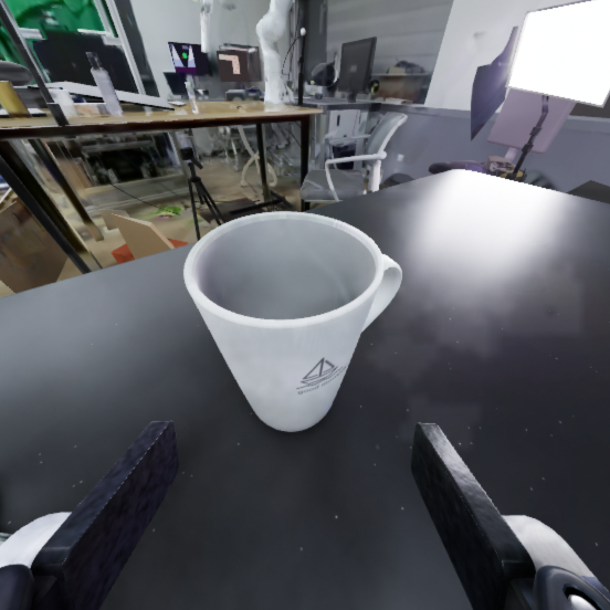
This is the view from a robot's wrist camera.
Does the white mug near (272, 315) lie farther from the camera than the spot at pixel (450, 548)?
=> Yes.
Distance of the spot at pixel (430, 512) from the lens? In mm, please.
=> It's roughly 76 millimetres from the lens.
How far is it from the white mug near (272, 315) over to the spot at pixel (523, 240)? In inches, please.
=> 16.7 inches or so.
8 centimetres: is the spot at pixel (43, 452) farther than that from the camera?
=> Yes.
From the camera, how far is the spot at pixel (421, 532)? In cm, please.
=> Approximately 13.6 centimetres.
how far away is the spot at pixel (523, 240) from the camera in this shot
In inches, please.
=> The camera is 13.9 inches from the spot at pixel (523, 240).
